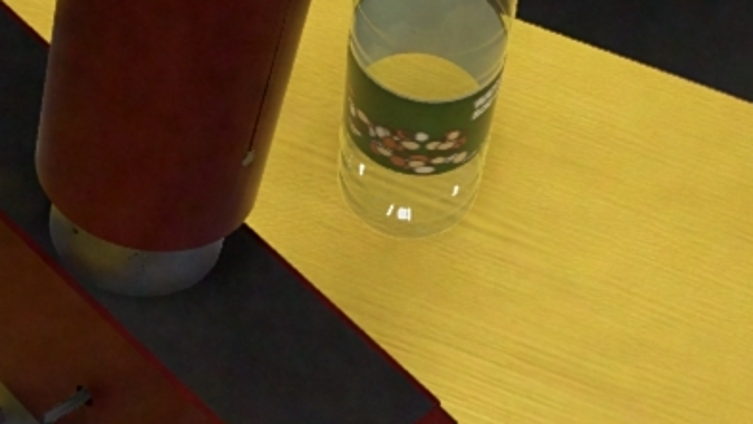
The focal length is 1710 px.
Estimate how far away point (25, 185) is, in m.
0.376
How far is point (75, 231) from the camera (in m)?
0.358
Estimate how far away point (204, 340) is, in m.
0.365
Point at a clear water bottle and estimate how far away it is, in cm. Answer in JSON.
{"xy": [451, 54], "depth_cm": 64.3}
